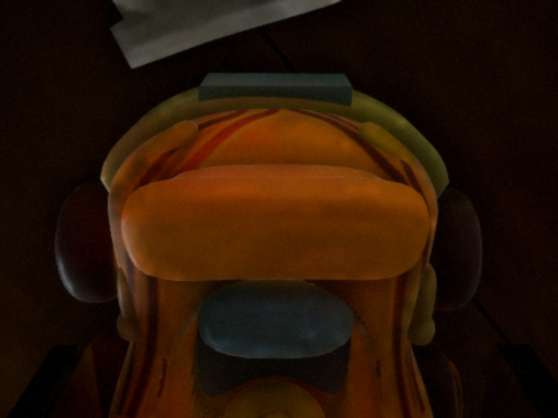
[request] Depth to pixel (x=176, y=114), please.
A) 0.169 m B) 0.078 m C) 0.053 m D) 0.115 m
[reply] D
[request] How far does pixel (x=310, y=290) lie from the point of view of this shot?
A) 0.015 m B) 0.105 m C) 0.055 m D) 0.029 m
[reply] B
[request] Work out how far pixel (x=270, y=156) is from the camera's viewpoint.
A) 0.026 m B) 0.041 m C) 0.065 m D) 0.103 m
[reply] D
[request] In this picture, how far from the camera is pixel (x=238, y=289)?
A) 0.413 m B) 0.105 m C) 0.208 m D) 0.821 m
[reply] B
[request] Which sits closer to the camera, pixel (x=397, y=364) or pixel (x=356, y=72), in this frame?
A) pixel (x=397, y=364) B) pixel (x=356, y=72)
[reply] A
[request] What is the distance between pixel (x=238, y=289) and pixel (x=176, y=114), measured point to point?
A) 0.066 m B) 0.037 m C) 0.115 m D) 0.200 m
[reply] B
